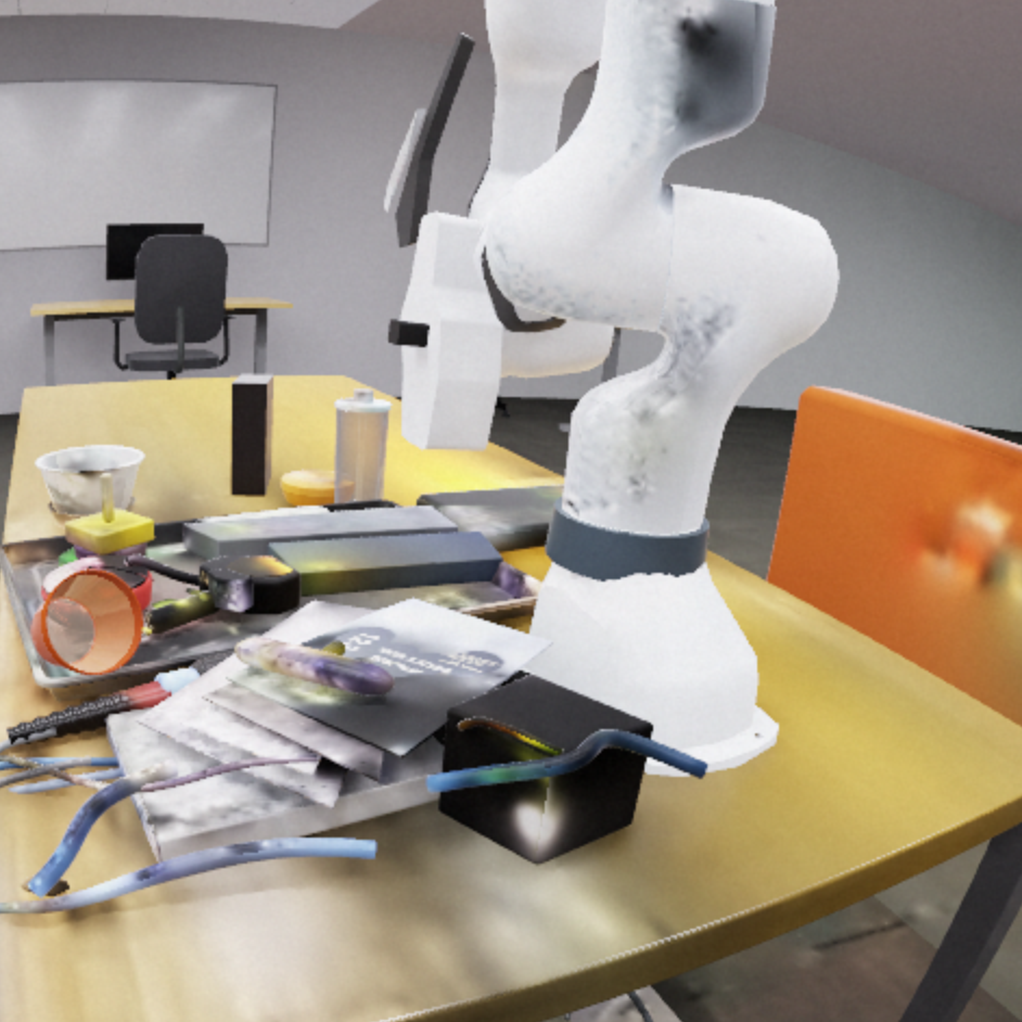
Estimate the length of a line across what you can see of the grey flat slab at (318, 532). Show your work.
Actual span ≈ 29.0 cm
Opposite edges: (182, 543), (451, 522)
Span in the image = √((451 - 182)² + (543 - 522)²) = 270 px
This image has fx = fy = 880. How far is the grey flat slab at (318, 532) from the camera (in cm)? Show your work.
Distance = focal length · actual span / span in the image = 880 · 29.0 / 270 = 94.5 cm
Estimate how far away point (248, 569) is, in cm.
77.3
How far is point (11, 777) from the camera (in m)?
0.492
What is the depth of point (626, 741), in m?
0.460
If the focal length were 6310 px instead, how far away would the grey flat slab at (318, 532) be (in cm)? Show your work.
Distance = focal length · actual span / span in the image = 6310 · 29.0 / 270 = 677.7 cm
